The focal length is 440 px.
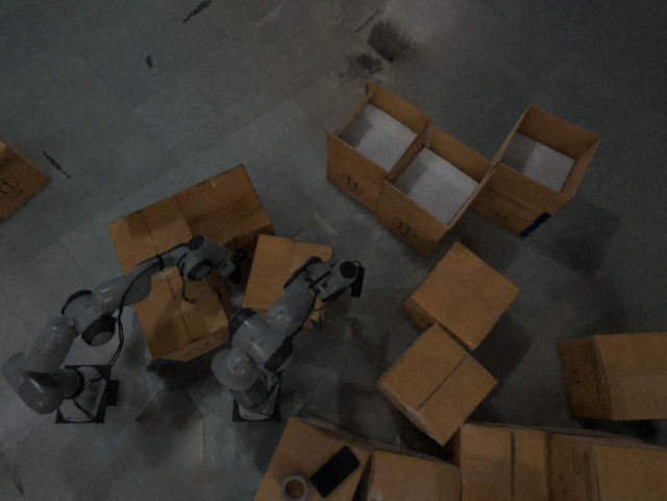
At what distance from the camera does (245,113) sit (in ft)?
8.216

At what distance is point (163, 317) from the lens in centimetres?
184.6

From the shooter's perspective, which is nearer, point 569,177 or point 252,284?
point 252,284

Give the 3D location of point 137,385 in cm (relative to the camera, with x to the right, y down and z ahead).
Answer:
(-92.2, 63.3, 207.9)

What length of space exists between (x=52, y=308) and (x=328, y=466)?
5.117ft

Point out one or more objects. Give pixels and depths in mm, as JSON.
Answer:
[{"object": "brown box", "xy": [302, 437], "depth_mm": 1701}, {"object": "open box", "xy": [507, 207], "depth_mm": 2106}]

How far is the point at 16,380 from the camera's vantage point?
5.001ft

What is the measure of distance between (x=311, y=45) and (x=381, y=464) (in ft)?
7.436

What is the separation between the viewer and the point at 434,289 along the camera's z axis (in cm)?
187.4

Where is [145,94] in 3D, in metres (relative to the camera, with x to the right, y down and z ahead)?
(-1.083, -0.897, 2.549)

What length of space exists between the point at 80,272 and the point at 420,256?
1.723 meters

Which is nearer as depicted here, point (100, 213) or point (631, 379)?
point (631, 379)

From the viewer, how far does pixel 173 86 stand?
2563 mm

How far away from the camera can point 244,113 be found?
2504 millimetres

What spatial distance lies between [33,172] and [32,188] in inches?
4.04

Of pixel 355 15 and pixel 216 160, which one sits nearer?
pixel 216 160

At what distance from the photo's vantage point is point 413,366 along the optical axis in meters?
1.777

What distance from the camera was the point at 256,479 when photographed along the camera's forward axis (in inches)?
77.00
